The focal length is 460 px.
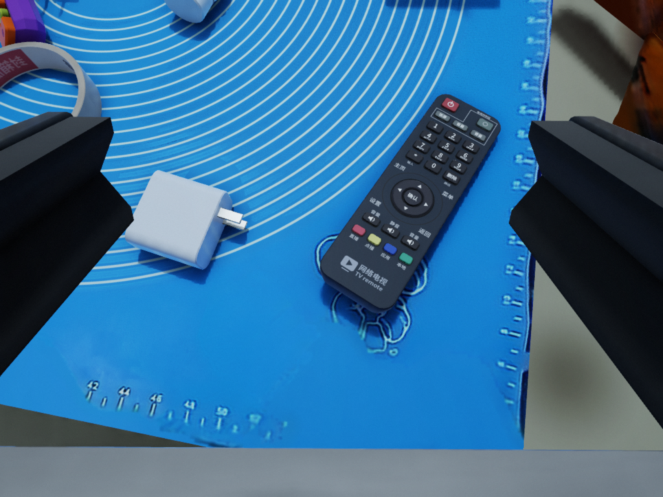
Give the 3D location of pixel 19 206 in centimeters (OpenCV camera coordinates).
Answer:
(-4.3, -0.6, 6.3)

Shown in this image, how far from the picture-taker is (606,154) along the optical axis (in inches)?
2.68

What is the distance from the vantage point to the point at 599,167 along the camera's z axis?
0.209 feet

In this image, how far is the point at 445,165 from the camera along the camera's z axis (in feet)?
0.930

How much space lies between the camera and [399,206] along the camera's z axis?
26.9cm

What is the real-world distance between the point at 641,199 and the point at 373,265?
7.88 inches

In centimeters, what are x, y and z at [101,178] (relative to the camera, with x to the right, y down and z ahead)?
(-4.5, -1.4, 9.0)

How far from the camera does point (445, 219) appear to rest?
26.9cm

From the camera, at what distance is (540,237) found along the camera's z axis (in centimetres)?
8.3

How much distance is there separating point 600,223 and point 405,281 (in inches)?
7.20

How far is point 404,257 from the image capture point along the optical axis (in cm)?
25.6

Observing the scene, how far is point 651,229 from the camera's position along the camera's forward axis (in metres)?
0.053

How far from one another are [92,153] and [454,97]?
0.270 m

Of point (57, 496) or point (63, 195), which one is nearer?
point (57, 496)

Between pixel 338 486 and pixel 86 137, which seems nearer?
pixel 338 486

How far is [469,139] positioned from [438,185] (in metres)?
0.042

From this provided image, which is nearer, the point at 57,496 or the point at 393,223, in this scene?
the point at 57,496

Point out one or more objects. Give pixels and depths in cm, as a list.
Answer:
- black remote control (375,261): 25.5 cm
- white charger (168,222): 26.5 cm
- tape roll (21,55): 31.1 cm
